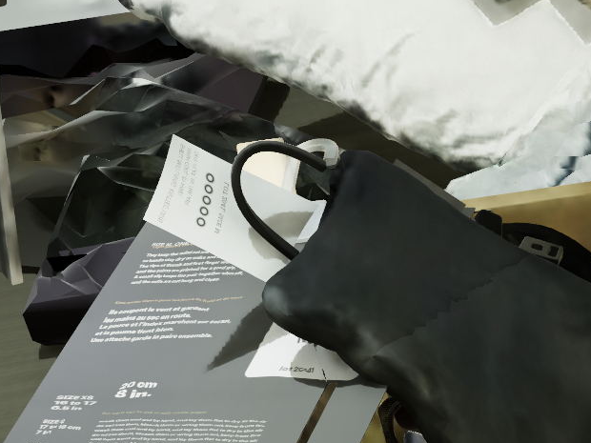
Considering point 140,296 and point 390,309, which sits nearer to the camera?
point 390,309

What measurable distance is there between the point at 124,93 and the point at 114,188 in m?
0.330

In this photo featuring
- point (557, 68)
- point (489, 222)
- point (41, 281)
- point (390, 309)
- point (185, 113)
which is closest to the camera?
point (390, 309)

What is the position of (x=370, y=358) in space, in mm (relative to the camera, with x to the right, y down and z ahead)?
(23, 42, 661)

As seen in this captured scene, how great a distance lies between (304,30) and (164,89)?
1.642 ft

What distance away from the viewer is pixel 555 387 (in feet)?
2.212

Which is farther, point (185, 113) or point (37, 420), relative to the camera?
point (185, 113)

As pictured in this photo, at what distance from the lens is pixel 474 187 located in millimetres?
1938

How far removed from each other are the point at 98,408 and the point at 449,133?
1.351 metres

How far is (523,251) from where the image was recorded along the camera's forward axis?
2.298 feet

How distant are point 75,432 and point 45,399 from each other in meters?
0.025

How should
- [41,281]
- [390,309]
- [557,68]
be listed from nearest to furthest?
[390,309] → [557,68] → [41,281]

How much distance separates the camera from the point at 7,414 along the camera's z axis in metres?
2.044

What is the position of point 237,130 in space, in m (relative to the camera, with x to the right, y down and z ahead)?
(-0.066, -0.103, 2.460)

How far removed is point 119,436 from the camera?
0.681 metres

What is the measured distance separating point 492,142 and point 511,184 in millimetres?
105

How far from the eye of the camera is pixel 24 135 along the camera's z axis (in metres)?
2.562

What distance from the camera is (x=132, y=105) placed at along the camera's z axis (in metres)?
2.575

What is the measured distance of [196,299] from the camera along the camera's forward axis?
0.730 meters

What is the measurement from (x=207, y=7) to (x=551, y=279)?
1500mm

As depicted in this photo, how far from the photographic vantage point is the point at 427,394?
66.0cm

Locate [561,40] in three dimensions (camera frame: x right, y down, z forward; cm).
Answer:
(24.7, -16.8, 200.2)
